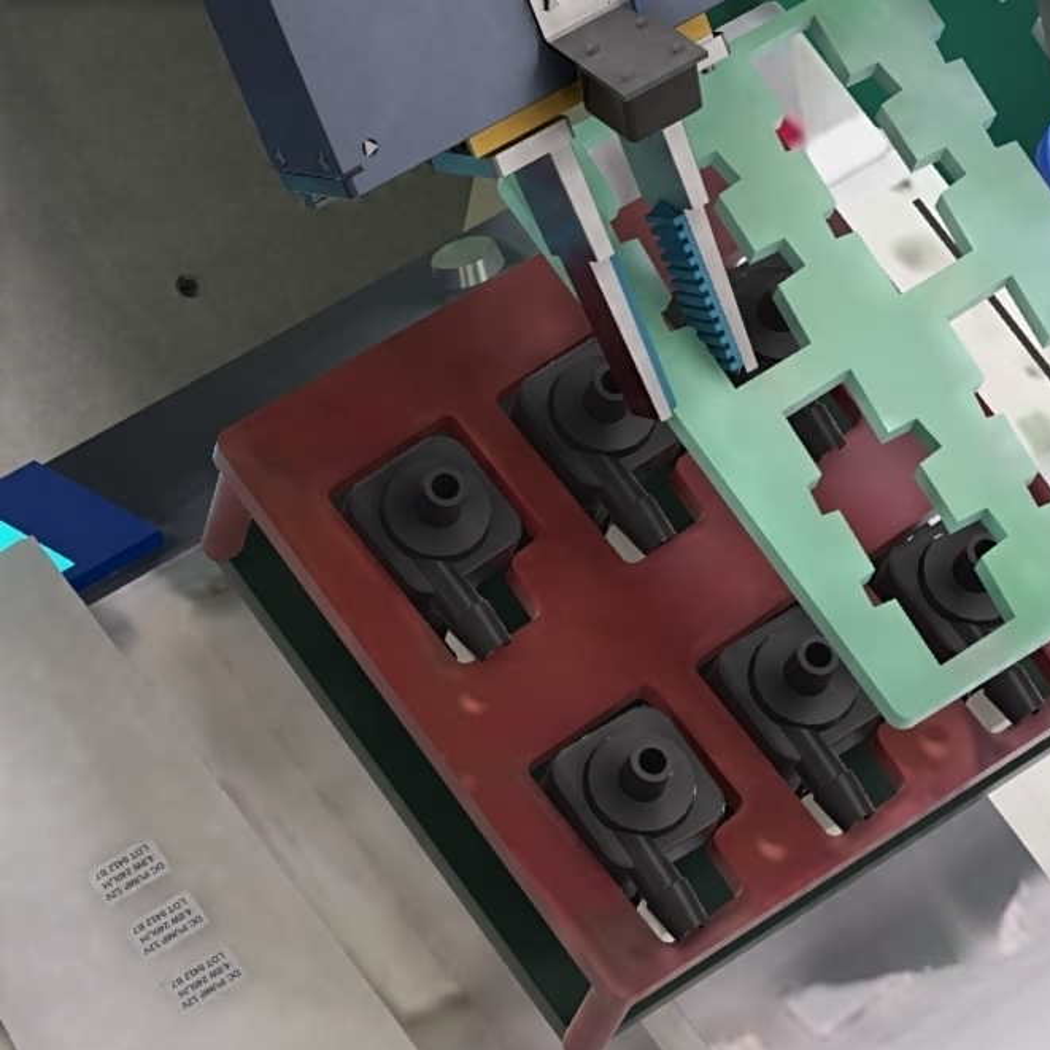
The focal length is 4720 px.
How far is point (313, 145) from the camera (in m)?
1.210
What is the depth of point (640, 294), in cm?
129.8
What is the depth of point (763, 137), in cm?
132.6
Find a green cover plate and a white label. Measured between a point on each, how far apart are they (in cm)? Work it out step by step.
Green cover plate: at (1026, 586), depth ≈ 128.8 cm
White label: at (199, 980), depth ≈ 138.0 cm
Gap across the image ≈ 26.4 cm
Depth gap = 138.0 − 128.8 = 9.2 cm
Straight-line distance = √(gap across the image² + depth gap²) = √(26.4² + 9.2²) = 28.0 cm
